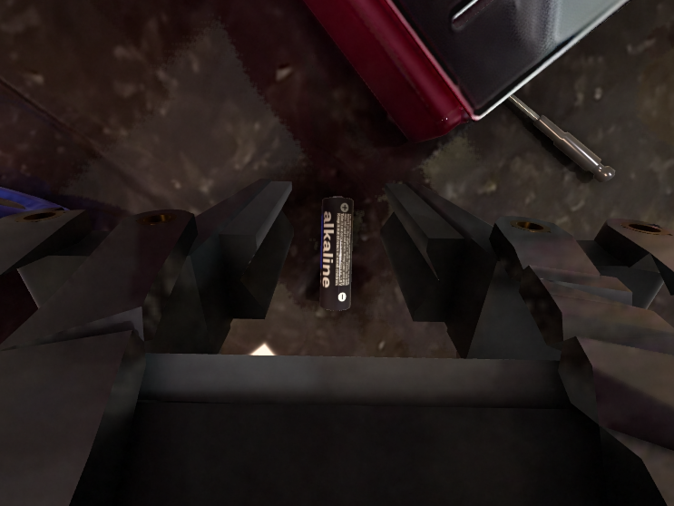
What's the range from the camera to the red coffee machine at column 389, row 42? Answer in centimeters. About 9.4 centimeters from the camera.
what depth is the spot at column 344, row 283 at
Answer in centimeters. I'd say 12.0 centimeters.
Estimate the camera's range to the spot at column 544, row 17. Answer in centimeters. Looks like 9.3 centimeters.
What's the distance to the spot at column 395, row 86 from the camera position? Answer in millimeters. 103 millimeters or so.
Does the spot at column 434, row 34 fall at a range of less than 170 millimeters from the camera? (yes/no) yes
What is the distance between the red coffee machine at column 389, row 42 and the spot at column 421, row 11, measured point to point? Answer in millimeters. Roughly 14 millimeters.
